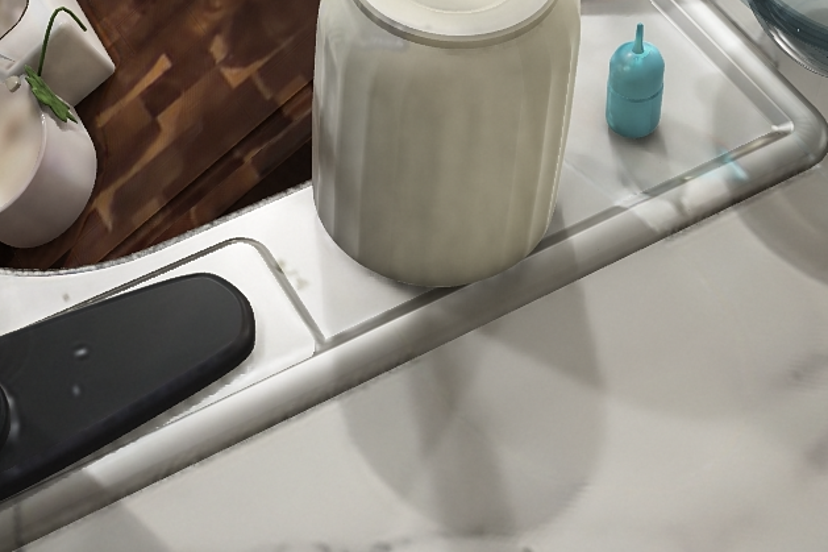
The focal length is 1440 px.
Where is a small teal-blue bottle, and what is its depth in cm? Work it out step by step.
Position in the image: (623, 108)
Opposite edges: (607, 87), (663, 91)
Span in the image = √((663 - 607)² + (91 - 87)²) = 56 px
Real span ≈ 2.5 cm
Depth = focal length · real span / span in the image = 1440 · 2.5 / 56 = 64.3 cm
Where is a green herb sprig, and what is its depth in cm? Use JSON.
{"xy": [58, 104], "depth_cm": 76.0}
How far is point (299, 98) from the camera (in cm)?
73.6
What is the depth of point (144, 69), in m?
0.79
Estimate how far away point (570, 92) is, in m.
0.57
